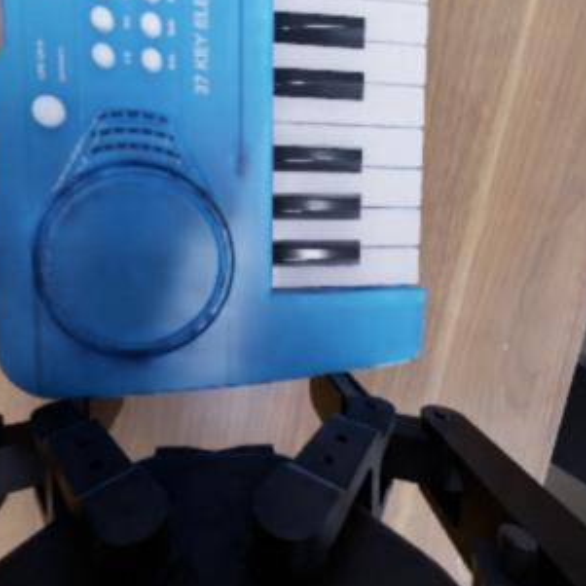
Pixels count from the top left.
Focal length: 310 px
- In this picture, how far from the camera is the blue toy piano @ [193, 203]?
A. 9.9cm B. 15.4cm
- A.
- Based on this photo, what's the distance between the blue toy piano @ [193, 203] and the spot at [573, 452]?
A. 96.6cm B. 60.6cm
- B.
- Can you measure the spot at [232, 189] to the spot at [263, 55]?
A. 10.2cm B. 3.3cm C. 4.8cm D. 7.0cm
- C.
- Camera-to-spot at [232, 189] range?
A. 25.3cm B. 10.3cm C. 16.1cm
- B.
